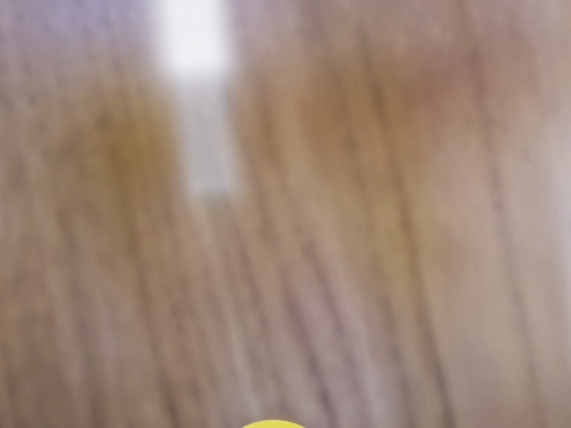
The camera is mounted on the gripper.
I want to know how far the surface at (x=445, y=293) is from the camera. Use inches. Format: JSON -> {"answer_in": 4}
depth from camera for the surface at (x=210, y=422)
Use inches. Format: JSON -> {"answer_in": 3}
From the viewpoint of this shot, is the surface at (x=120, y=427) under 2in away? Format: JSON -> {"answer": false}
Camera-to-surface at (x=200, y=198) range in inches? Format: JSON -> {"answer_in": 4}
